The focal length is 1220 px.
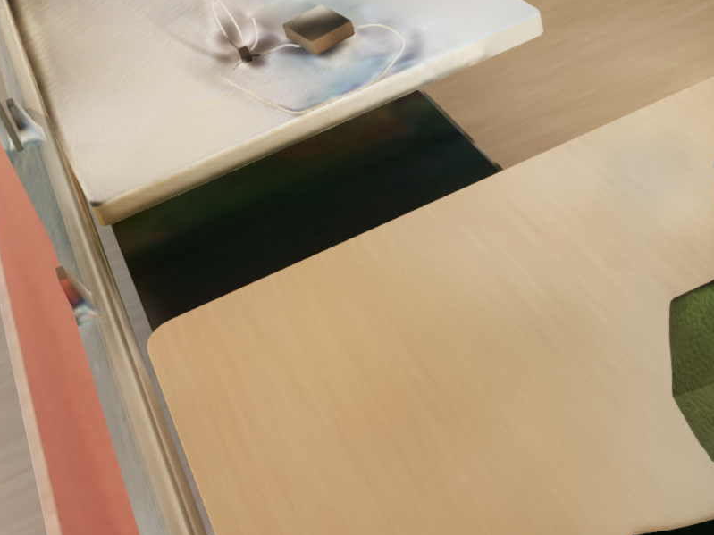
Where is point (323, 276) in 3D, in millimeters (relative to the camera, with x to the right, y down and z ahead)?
(-42, 11, 1549)

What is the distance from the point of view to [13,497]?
8.104 feet

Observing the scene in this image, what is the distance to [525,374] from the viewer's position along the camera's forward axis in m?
1.327

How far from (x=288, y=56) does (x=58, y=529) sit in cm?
133.3

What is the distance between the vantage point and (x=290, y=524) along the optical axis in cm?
124.8

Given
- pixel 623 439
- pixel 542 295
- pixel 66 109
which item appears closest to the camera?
pixel 623 439

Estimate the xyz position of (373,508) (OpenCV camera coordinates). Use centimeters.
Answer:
(1.7, 24.3, 123.7)

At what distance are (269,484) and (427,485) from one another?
6.83 inches

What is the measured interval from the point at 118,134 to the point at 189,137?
0.144 m

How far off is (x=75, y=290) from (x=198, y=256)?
1.190 feet

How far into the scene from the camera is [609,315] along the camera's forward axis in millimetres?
1364

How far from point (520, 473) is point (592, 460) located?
72 mm

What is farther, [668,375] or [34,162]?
[34,162]

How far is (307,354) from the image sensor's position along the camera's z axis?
1.442 meters

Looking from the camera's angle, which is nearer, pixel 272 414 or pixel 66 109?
pixel 272 414

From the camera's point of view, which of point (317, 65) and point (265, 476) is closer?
point (265, 476)

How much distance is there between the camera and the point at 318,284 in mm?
1539

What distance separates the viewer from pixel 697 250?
55.51 inches

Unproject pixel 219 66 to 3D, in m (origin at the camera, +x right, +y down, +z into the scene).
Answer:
(-0.234, -0.342, 2.050)

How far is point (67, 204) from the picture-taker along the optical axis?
5.819ft

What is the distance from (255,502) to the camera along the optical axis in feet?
4.210

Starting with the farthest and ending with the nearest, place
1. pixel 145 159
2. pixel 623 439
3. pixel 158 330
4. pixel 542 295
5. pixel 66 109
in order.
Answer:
pixel 66 109 > pixel 145 159 > pixel 158 330 > pixel 542 295 > pixel 623 439

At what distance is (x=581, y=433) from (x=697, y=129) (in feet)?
1.740
